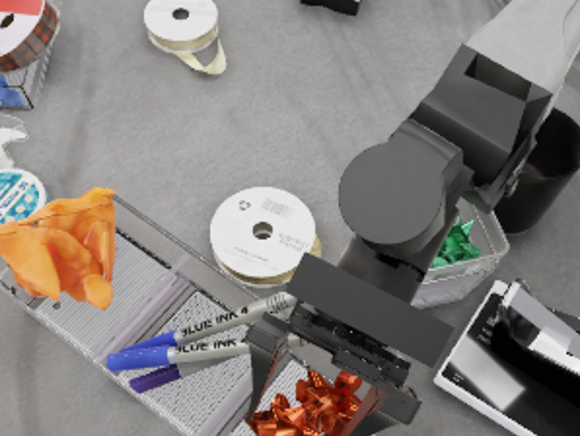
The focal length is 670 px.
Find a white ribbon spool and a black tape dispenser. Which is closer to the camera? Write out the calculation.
White ribbon spool: at (172, 30), depth ≈ 74.5 cm
Black tape dispenser: at (524, 337), depth ≈ 54.9 cm
Depths: 54.9 < 74.5
Closer: black tape dispenser
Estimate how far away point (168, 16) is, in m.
0.754
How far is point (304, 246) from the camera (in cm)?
62.5
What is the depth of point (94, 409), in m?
0.577
